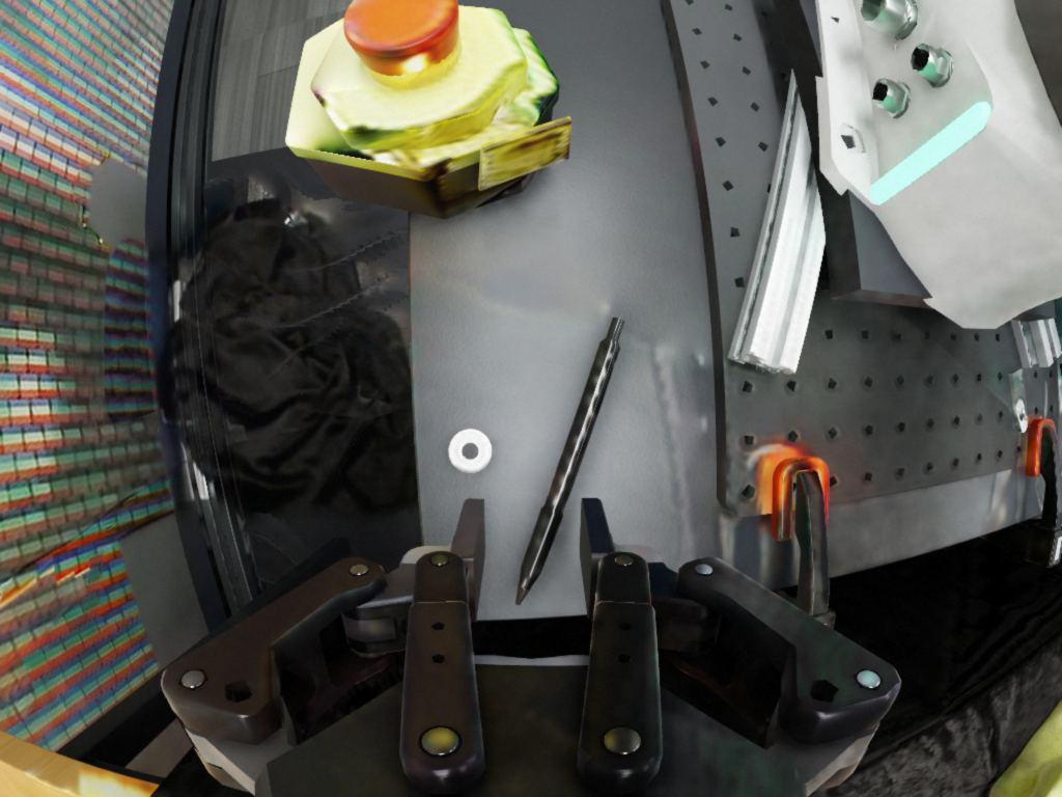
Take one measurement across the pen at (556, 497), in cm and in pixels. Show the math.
Physical size ~ 14.3 cm
Endpoints: (519, 604), (619, 318)
Size in pixels = sqrt((619 - 519)**2 + (604 - 318)**2) = 303 px
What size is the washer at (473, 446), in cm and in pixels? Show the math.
Physical size ~ 2.1 cm
Endpoints: (454, 466), (485, 435)
Size in pixels = sqrt((485 - 454)**2 + (466 - 435)**2) = 44 px
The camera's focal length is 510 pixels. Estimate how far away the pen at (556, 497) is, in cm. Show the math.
Distance from the camera = focal length * physical size / size in pixels = 510 * 14.3 / 303 = 24.1 cm
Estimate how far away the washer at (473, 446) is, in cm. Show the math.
Distance from the camera = focal length * physical size / size in pixels = 510 * 2.1 / 44 = 24.3 cm
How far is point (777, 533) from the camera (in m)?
0.221
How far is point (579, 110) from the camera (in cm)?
24.2
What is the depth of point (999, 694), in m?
0.167
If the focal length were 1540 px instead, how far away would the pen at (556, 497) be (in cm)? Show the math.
Distance from the camera = focal length * physical size / size in pixels = 1540 * 14.3 / 303 = 72.7 cm
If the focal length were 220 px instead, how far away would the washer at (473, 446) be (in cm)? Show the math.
Distance from the camera = focal length * physical size / size in pixels = 220 * 2.1 / 44 = 10.5 cm
